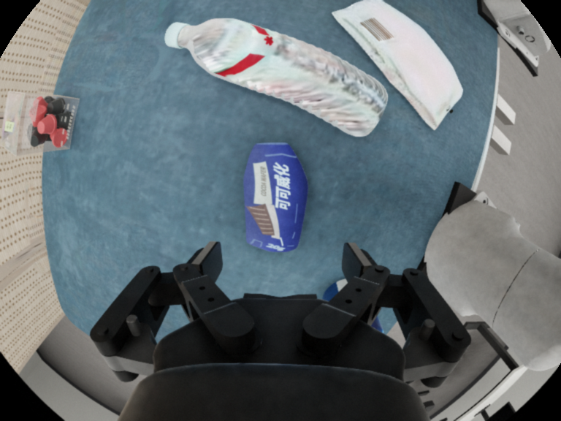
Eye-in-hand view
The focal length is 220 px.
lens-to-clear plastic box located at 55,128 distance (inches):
7.1
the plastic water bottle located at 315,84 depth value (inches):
6.3
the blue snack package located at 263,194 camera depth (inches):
9.0
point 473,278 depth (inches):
6.8
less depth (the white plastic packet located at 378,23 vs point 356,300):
point 356,300
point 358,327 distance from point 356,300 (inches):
0.4
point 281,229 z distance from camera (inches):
9.3
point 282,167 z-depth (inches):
8.8
